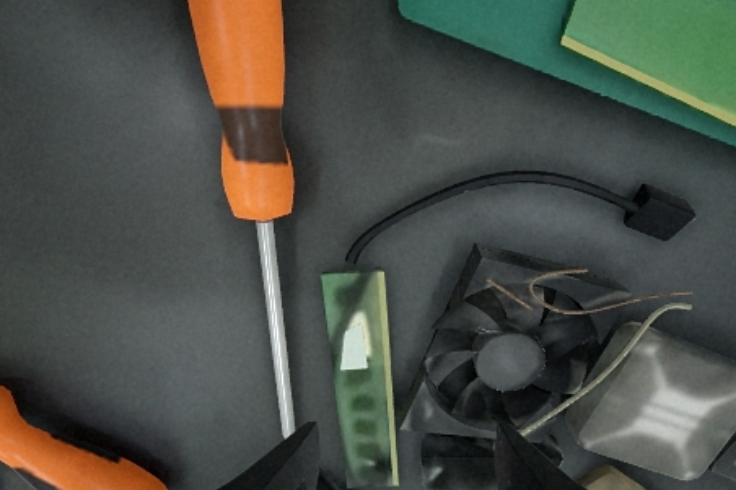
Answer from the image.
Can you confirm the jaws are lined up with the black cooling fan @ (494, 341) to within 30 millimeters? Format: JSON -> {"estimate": false}
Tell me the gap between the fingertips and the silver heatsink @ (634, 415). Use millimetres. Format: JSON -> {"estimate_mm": 147}
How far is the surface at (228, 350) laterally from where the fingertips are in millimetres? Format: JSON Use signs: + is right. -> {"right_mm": -94}
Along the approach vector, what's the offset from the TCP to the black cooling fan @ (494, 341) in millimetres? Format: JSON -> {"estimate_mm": 76}
